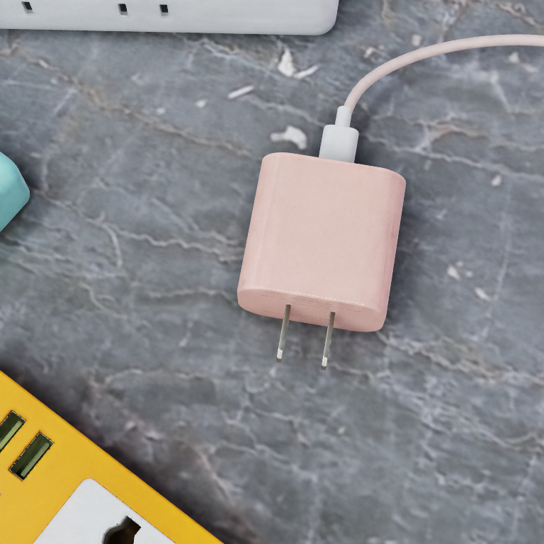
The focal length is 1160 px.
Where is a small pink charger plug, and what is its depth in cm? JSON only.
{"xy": [307, 203], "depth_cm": 32.7}
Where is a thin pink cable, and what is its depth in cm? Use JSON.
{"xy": [431, 49], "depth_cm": 35.5}
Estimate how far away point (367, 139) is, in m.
0.363
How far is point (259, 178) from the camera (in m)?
0.336
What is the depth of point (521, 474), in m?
0.331
